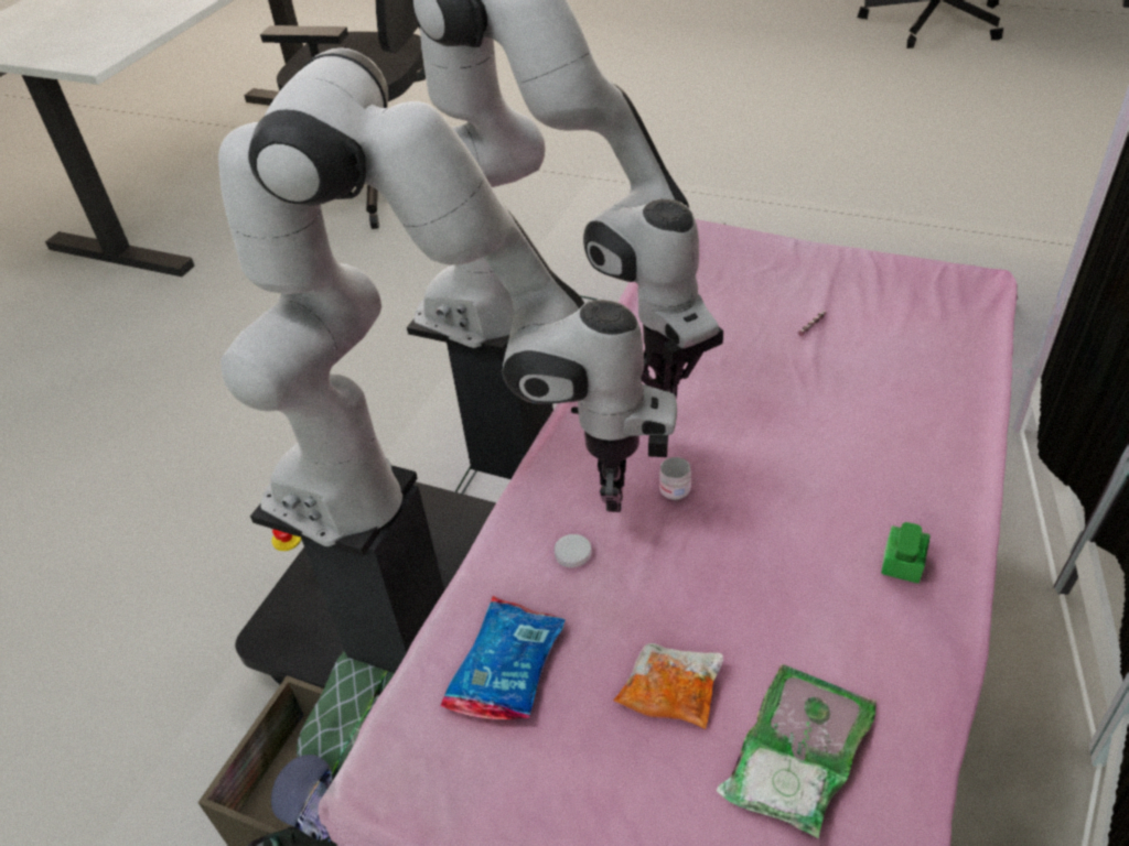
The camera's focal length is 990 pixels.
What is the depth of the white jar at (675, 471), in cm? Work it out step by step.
Actual size ~ 6.6 cm
Edge pixels: (675, 457), (675, 499)
Size in pixels = 499 - 457 = 42 px
Depth = focal length * actual size / size in pixels = 990 * 6.6 / 42 = 155.6 cm
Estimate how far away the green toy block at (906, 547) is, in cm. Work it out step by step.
Actual size ~ 7.9 cm
Edge pixels: (899, 578), (913, 523)
Size in pixels = sqrt((913 - 899)**2 + (578 - 523)**2) = 57 px
Depth = focal length * actual size / size in pixels = 990 * 7.9 / 57 = 137.2 cm
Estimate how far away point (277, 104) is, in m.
1.032
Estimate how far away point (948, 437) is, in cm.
157.9
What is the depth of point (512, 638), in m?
1.326
